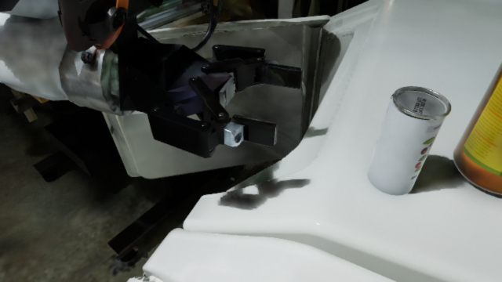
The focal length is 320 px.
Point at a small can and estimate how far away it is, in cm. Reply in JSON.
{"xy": [414, 135], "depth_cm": 24.0}
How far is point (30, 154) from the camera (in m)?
1.679
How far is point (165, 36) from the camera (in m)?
0.688
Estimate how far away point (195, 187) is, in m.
1.325
